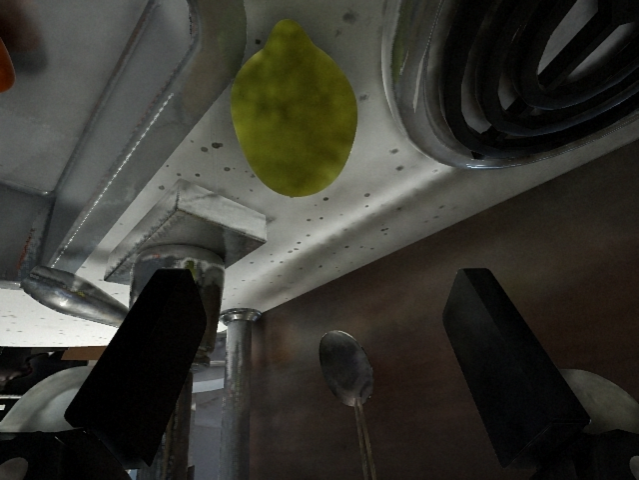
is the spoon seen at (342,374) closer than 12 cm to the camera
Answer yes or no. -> no
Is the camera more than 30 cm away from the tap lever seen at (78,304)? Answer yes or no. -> no
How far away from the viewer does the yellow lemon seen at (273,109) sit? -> approximately 7.7 cm
